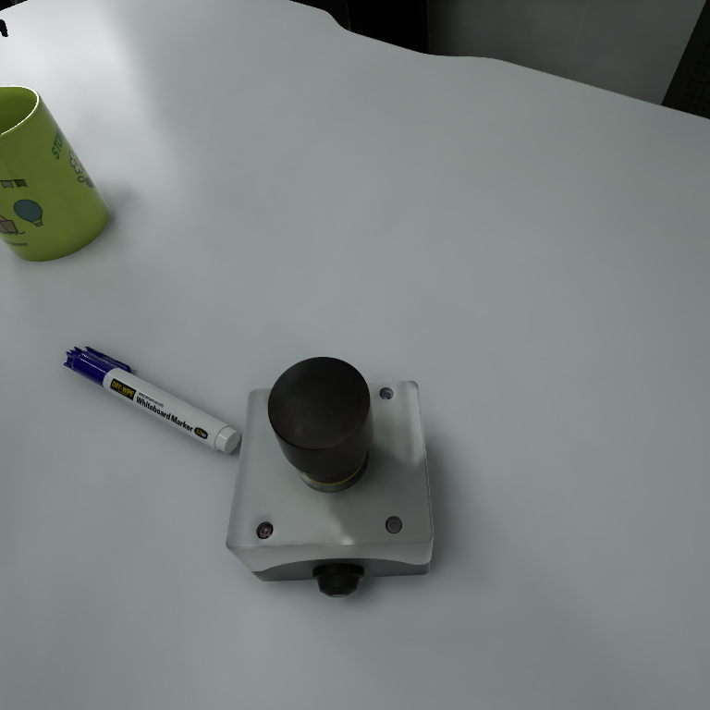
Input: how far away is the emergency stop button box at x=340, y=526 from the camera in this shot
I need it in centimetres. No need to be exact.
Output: The depth is 18 cm.
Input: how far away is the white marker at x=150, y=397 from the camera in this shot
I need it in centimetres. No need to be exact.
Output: The depth is 27 cm.
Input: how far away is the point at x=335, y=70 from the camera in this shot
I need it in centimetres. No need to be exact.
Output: The depth is 52 cm.
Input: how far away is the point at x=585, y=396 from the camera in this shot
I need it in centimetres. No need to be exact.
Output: The depth is 26 cm.
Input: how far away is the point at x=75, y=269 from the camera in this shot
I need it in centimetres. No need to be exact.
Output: The depth is 37 cm.
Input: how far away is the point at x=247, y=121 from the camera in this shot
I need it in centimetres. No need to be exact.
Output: The depth is 47 cm.
